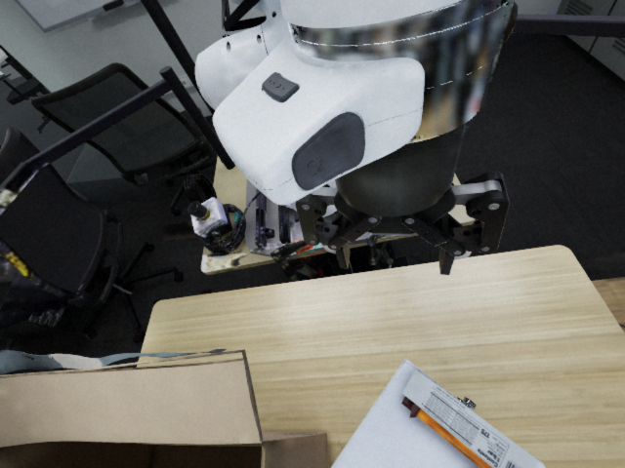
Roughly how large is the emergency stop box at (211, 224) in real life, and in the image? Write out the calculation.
Actual size ≈ 10.8 cm
Edge pixels: (205, 201), (216, 240)
Size in pixels = sqrt((216 - 205)^2 + (240 - 201)^2) = 41 px
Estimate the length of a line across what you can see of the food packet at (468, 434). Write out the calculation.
Actual size ≈ 4.0 cm
Edge pixels: (458, 449), (481, 418)
Size in pixels = sqrt((481 - 458)^2 + (449 - 418)^2) = 39 px
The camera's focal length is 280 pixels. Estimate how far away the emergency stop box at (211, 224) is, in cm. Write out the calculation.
Distance = focal length * actual size / size in pixels = 280 * 10.8 / 41 = 73.8 cm
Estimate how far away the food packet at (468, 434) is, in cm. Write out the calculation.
Distance = focal length * actual size / size in pixels = 280 * 4.0 / 39 = 28.7 cm
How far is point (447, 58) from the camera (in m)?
0.092
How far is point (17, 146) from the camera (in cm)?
100.5
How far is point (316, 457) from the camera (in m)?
0.391
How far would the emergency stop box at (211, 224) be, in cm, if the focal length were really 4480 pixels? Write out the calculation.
Distance = focal length * actual size / size in pixels = 4480 * 10.8 / 41 = 1180.1 cm
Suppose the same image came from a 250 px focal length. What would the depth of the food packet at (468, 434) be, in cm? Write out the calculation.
Distance = focal length * actual size / size in pixels = 250 * 4.0 / 39 = 25.6 cm
